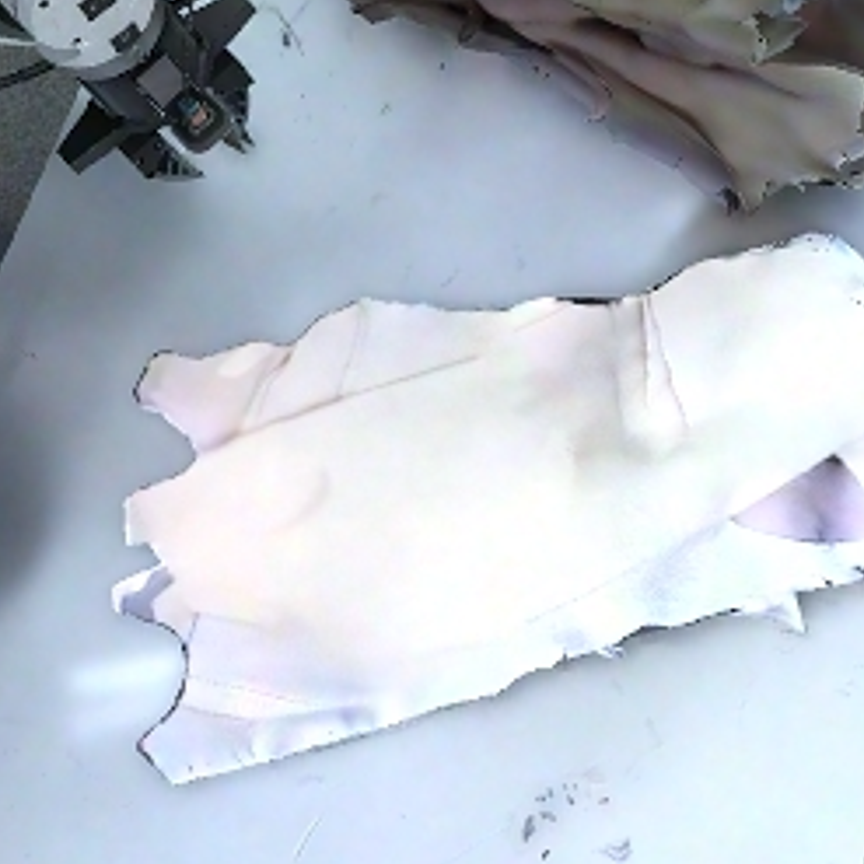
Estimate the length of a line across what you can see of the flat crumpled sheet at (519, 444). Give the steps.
Real span ≈ 25.4 cm
Edge pixels: (486, 308), (571, 657)
Span in pixels = √((571 - 486)² + (657 - 308)²) = 359 px
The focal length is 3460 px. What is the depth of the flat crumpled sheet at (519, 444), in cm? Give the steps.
Depth = focal length · real span / span in pixels = 3460 · 25.4 / 359 = 244.8 cm
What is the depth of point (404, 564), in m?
2.381
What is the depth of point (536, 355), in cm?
242.6
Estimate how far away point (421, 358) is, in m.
2.428
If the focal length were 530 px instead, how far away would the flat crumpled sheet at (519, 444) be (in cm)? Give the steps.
Depth = focal length · real span / span in pixels = 530 · 25.4 / 359 = 37.5 cm
